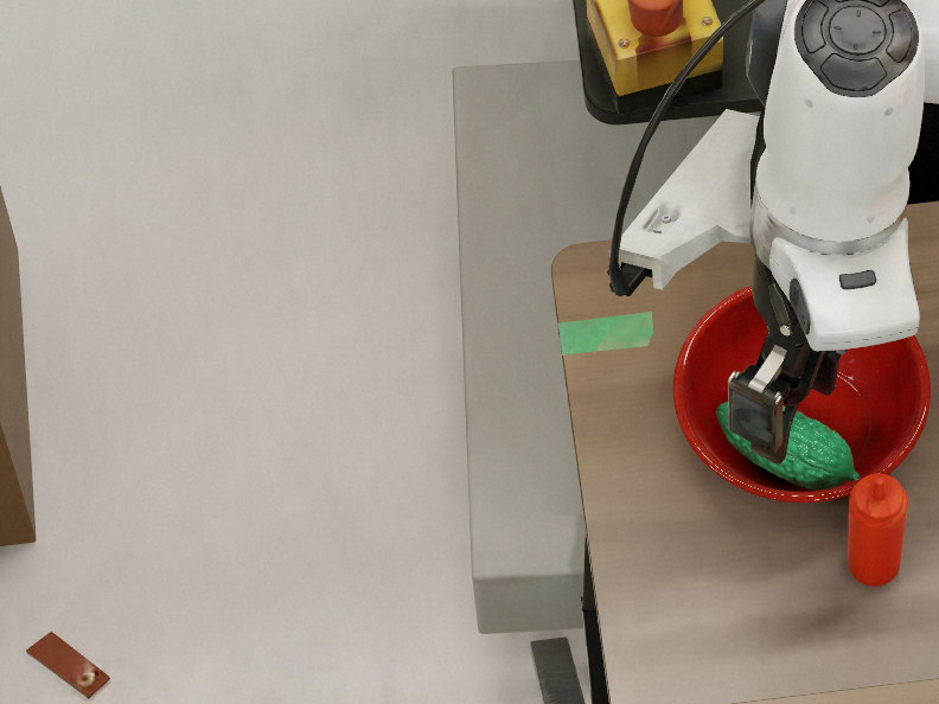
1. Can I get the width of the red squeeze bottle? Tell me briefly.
0.1 feet, roughly.
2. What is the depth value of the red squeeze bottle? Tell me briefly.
Roughly 8.5 feet.
